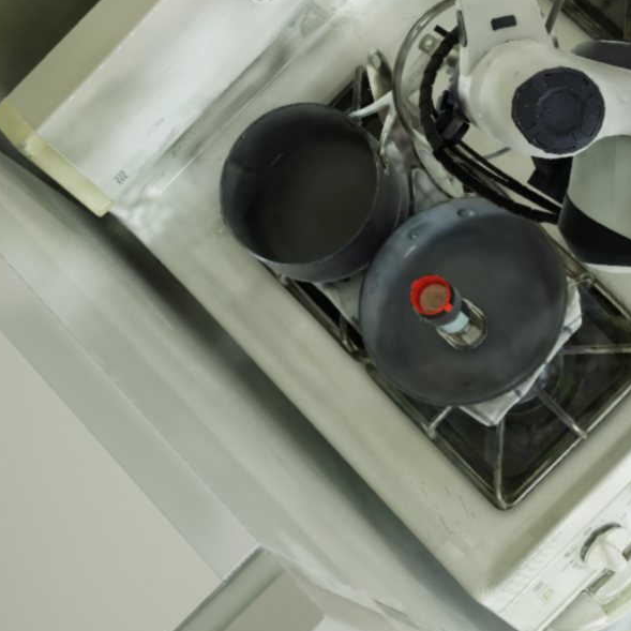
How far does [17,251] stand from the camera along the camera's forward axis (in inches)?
80.79

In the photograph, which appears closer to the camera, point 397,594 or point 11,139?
point 397,594

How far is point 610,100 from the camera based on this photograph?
6.466 ft

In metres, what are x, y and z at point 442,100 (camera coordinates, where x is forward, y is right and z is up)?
(2.248, 0.113, 0.190)

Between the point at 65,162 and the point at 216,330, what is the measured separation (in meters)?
0.467

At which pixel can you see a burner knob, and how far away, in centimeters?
(615, 537), 244.9 centimeters

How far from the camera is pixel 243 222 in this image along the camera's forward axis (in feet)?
8.254

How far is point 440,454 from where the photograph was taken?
2.472 metres

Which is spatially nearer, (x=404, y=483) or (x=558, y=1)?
(x=558, y=1)

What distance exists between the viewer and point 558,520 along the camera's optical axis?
240.6 centimetres

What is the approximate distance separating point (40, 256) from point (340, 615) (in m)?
0.459

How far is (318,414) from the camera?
8.217ft

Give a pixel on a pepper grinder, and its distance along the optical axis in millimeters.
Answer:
[471, 325], 2400 millimeters

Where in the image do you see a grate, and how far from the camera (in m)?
(449,455), 2.461 m

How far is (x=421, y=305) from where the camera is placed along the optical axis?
2353mm

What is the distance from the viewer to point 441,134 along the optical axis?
7.292 feet

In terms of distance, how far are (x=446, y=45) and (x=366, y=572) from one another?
467mm

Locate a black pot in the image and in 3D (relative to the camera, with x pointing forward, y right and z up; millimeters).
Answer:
[293, 185], at (2539, -22, 129)

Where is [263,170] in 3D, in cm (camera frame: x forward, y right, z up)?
(254.3, -5.2, 14.4)

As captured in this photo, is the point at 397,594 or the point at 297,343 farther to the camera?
the point at 297,343

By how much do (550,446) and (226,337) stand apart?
530 mm
